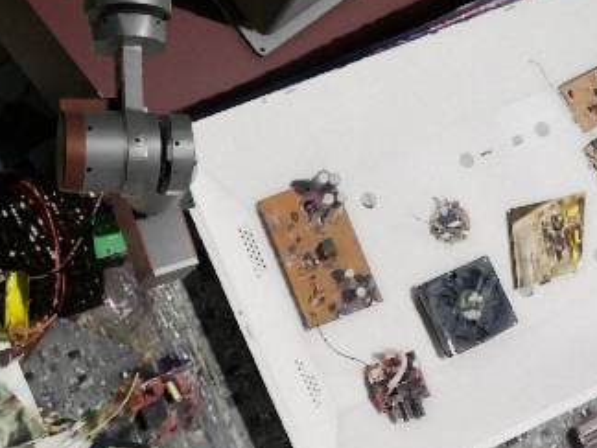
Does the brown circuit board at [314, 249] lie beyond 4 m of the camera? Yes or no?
no
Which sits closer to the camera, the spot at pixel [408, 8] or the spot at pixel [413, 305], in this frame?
the spot at pixel [413, 305]
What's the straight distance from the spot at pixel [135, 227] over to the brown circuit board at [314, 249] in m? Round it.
0.3 m
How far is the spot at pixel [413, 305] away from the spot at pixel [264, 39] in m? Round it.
0.6 m
